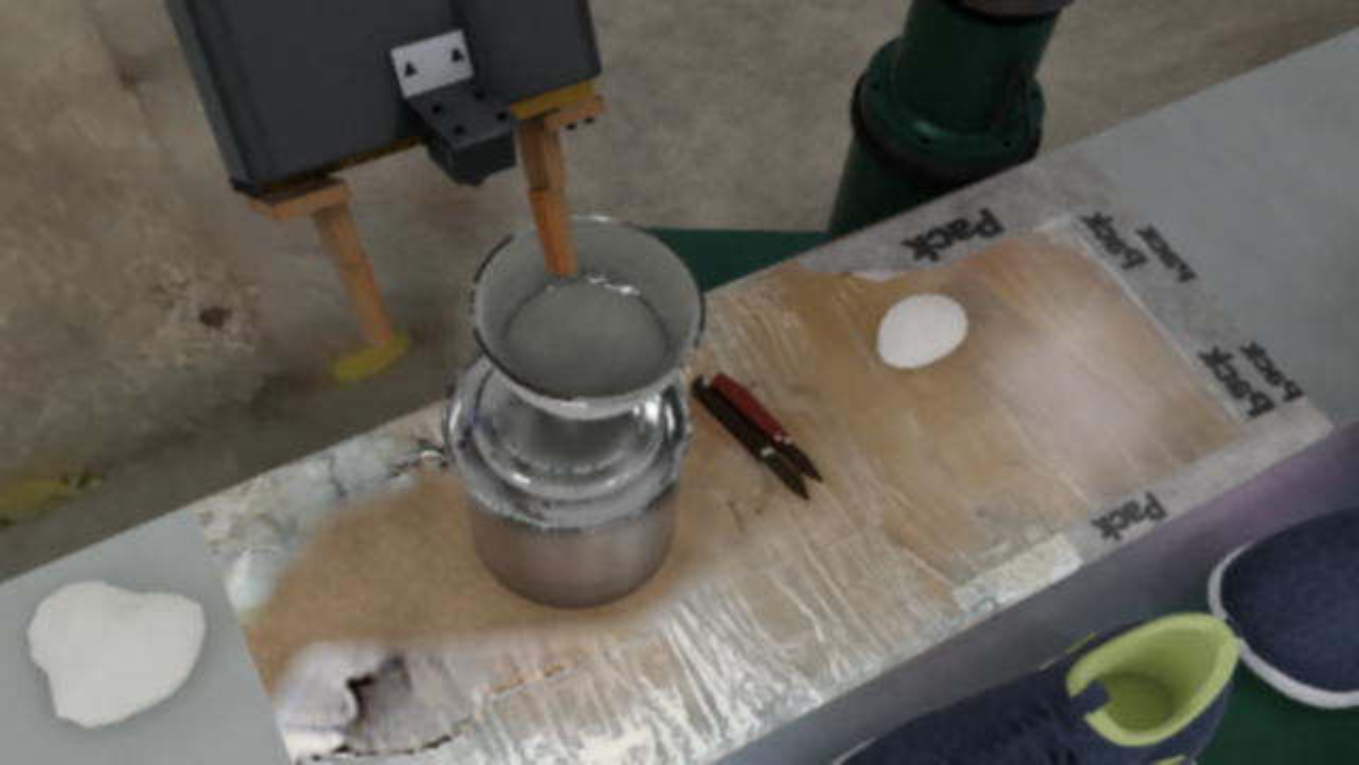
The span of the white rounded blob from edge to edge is 3.4 inches.
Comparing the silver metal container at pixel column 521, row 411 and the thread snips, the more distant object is the thread snips.
